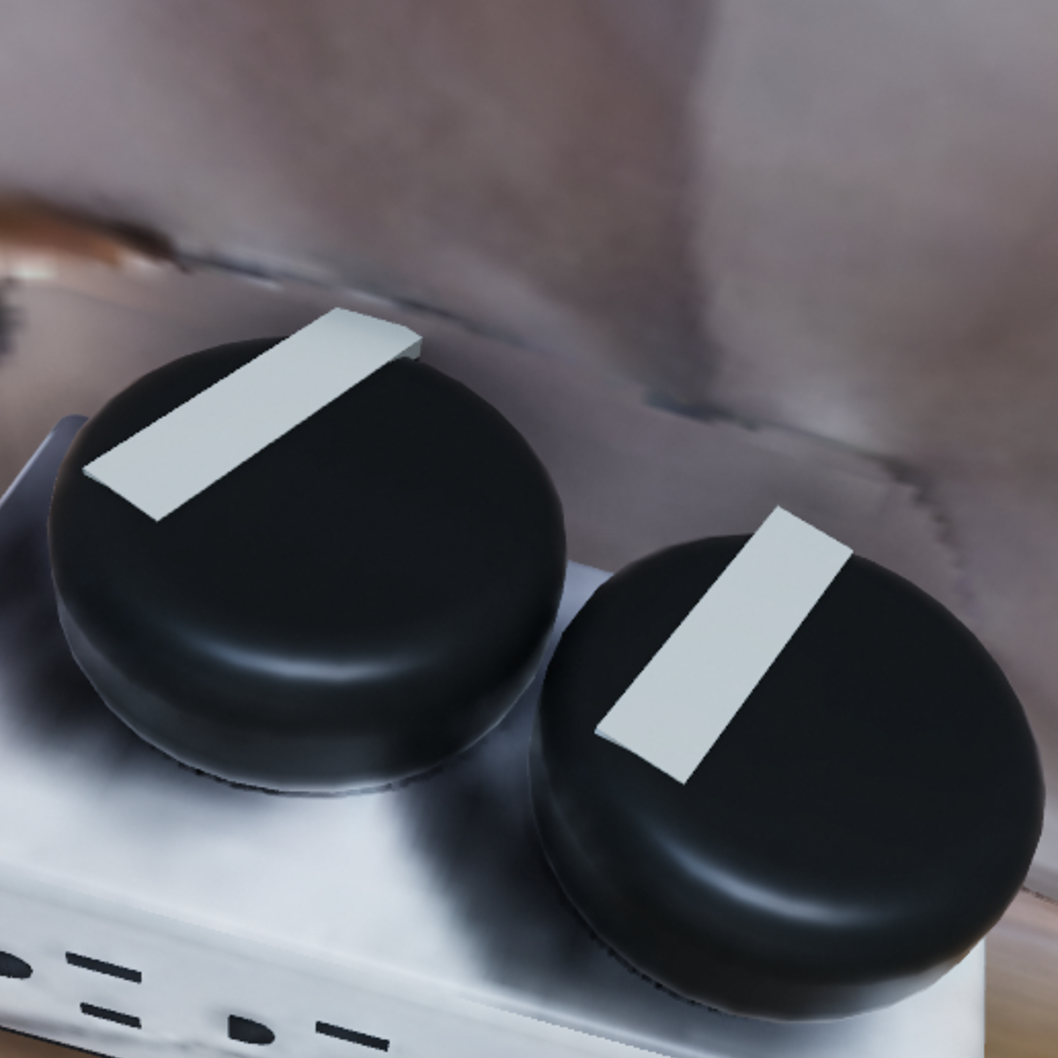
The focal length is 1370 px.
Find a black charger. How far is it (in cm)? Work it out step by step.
Position in the image: (304, 564)
Edge pixels: (65, 639), (555, 485)
Size in pixels = sqrt((555 - 65)^2 + (639 - 485)^2) = 514 px
Actual size: about 5.8 cm
Distance from the camera = focal length * actual size / size in pixels = 1370 * 5.8 / 514 = 15.5 cm
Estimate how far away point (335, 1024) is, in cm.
15.8
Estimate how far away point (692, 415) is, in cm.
17.7
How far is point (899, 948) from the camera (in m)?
0.14
